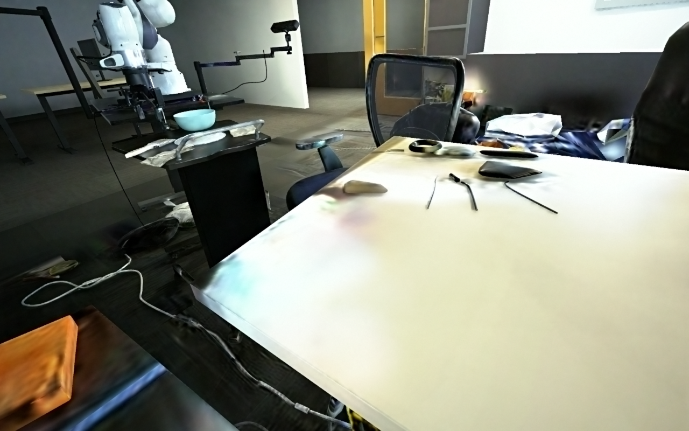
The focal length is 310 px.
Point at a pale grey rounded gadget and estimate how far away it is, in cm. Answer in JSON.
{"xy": [449, 149], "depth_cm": 75.5}
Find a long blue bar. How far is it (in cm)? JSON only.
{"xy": [112, 406], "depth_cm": 46.1}
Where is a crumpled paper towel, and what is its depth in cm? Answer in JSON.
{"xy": [164, 157], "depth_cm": 103.6}
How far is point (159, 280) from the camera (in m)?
1.597
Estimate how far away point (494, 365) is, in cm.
27.9
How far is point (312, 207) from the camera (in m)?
0.572
